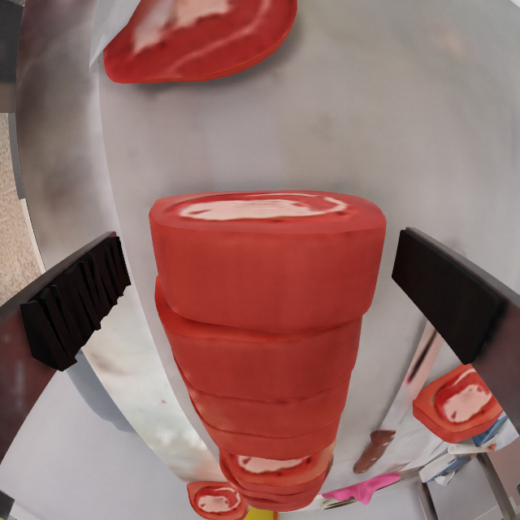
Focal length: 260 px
required vertical end effector shift to the long knife, wrist frame	Down: 11 centimetres.
required lateral move for the long knife	Right.
wrist-cam end effector alignment to the surface at <136, 179>	Left: 6 centimetres, up: 2 centimetres.
the surface at <398, 88> lateral offset from the jaws	Right: 7 centimetres.
